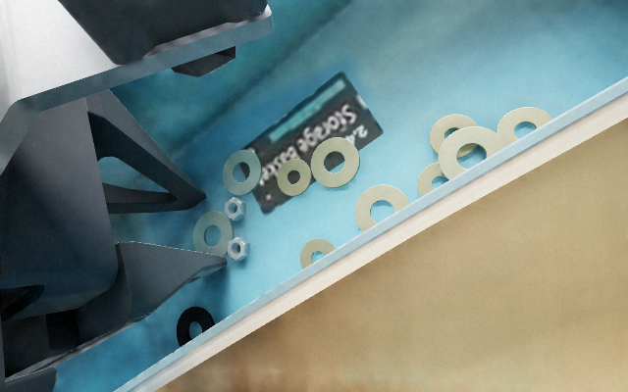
* **distance from camera to the small olive washer at pixel <283, 183> (metres):** 0.144
* **distance from camera to the point at <277, 12> (metres):** 0.135
* **distance from camera to the point at <412, 6> (metres):** 0.132
